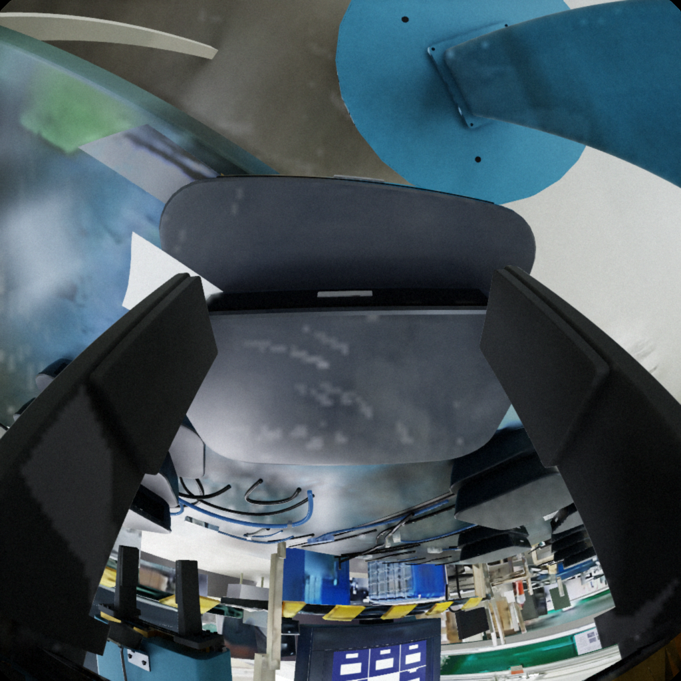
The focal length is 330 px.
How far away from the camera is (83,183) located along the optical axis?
12.1cm

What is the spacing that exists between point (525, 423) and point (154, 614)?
0.754 meters

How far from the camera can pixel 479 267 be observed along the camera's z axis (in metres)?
0.128

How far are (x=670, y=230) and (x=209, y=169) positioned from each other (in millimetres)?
1645

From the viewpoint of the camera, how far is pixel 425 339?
116mm

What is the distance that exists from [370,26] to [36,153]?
1.831ft

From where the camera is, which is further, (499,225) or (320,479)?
(320,479)

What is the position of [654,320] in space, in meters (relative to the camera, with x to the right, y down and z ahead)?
(1.620, -0.101, 1.127)

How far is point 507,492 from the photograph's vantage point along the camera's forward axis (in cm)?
23.0

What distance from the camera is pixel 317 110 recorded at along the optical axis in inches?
27.42

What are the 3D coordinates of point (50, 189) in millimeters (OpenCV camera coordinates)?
(-164, -86, 119)

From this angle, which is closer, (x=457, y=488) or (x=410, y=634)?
(x=457, y=488)

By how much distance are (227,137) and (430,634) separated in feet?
4.967

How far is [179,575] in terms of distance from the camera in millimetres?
198

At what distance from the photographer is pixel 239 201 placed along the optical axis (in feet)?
0.360

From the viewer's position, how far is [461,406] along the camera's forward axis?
14.3cm

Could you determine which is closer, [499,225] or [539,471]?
[499,225]
